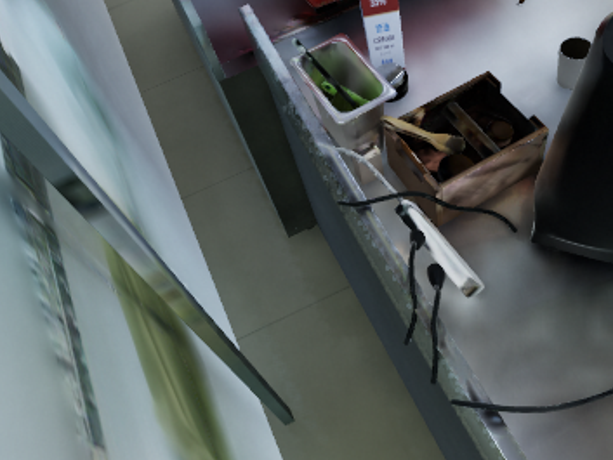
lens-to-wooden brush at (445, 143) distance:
37.0 in
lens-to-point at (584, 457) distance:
28.8 in
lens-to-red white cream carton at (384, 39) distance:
42.7 in
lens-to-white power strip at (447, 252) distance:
33.3 in
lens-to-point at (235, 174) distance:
85.0 in
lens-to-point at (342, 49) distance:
39.8 in
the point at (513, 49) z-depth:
44.3 in
